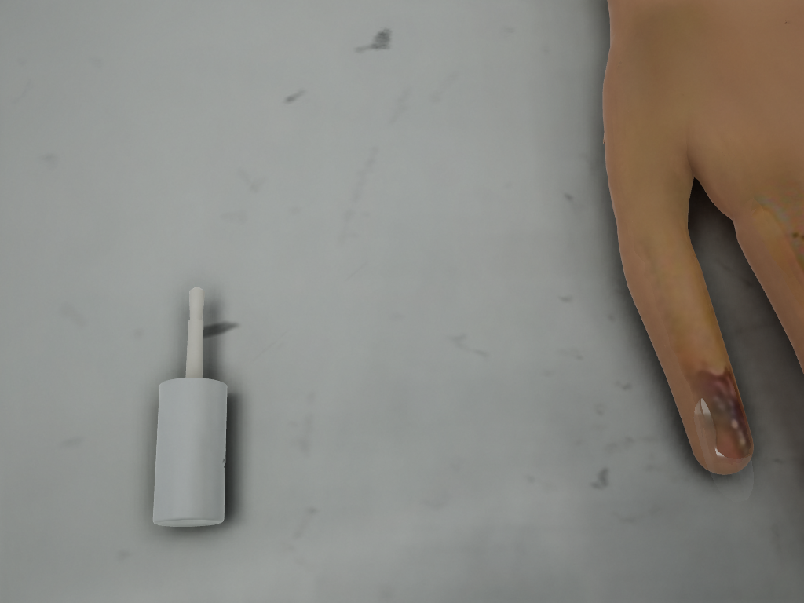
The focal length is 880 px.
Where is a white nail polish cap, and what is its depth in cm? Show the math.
Position in the image: (181, 425)
Opposite edges: (188, 526), (194, 287)
Size in pixels = √((194 - 188)² + (526 - 287)²) = 239 px
Actual size ≈ 5.7 cm
Distance = focal length × actual size / size in pixels = 880 × 5.7 / 239 = 21.0 cm
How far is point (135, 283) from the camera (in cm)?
22.7
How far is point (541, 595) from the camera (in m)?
0.19
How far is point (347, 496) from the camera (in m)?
0.20
